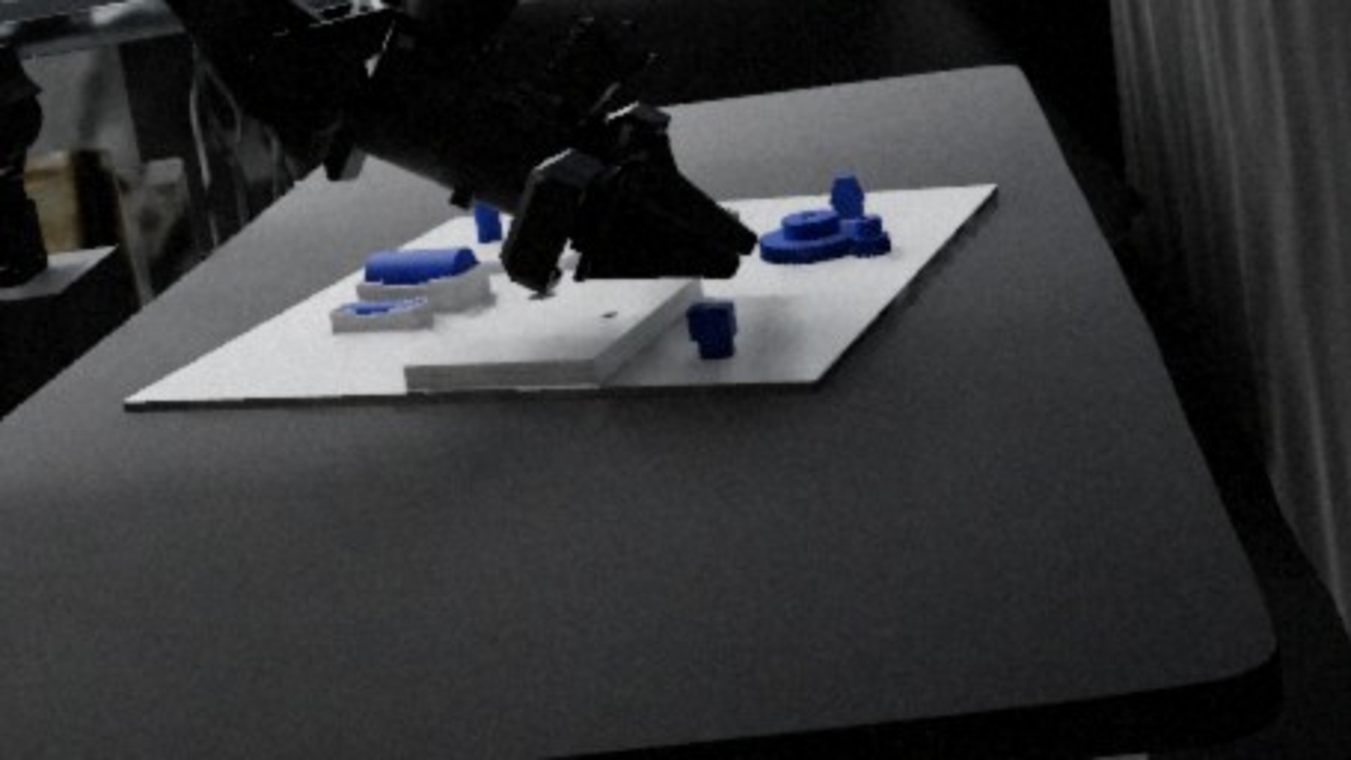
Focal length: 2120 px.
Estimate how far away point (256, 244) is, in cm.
149.7
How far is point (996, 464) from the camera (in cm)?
85.4
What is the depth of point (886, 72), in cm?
254.7
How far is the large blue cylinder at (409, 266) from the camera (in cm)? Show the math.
True span ≈ 6.4 cm
Opposite edges: (365, 269), (478, 263)
Span in pixels = sqrt((478 - 365)^2 + (269 - 263)^2) = 113 px
Distance from the camera = focal length * true span / span in pixels = 2120 * 6.4 / 113 = 120.1 cm
